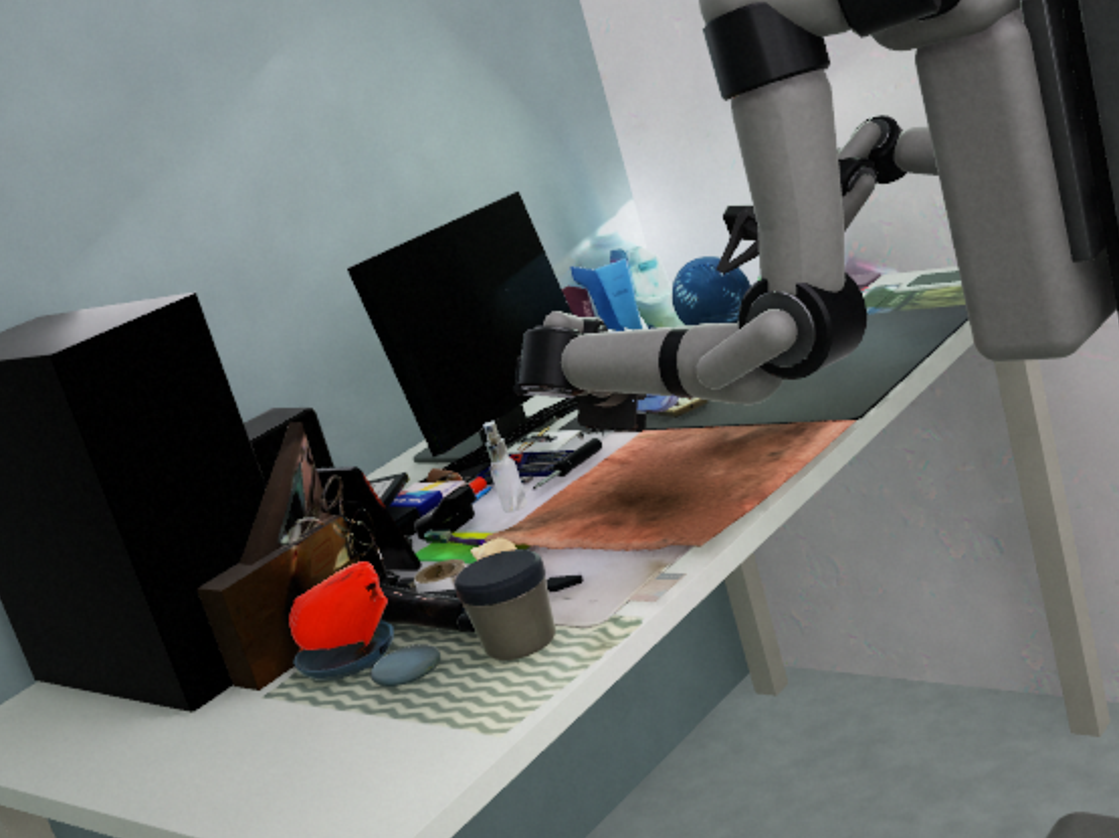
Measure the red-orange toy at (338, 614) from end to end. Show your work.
Physical span: about 9.5 cm
Opposite edges: (294, 637), (382, 593)
Apparent span = sqrt((382 - 294)^2 + (637 - 593)^2) = 98 px
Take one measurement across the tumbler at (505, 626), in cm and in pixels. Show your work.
Physical span: about 6.9 cm
Opposite edges: (478, 636), (551, 612)
Apparent span = sqrt((551 - 478)^2 + (636 - 612)^2) = 77 px
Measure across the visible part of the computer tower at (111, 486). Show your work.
Physical span: about 44.8 cm
Opposite edges: (42, 315), (201, 706)
Apparent span = sqrt((201 - 42)^2 + (706 - 315)^2) = 422 px
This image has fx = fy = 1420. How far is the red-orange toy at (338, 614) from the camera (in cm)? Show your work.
Distance = focal length * physical span / apparent span = 1420 * 9.5 / 98 = 137.7 cm
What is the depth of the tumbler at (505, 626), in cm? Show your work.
Distance = focal length * physical span / apparent span = 1420 * 6.9 / 77 = 127.2 cm
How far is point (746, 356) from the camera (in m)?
1.155
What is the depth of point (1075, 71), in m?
1.126
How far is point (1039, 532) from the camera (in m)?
2.081
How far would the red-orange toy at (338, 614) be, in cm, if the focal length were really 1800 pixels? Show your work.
Distance = focal length * physical span / apparent span = 1800 * 9.5 / 98 = 174.5 cm
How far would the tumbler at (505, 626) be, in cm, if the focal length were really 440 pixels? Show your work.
Distance = focal length * physical span / apparent span = 440 * 6.9 / 77 = 39.4 cm
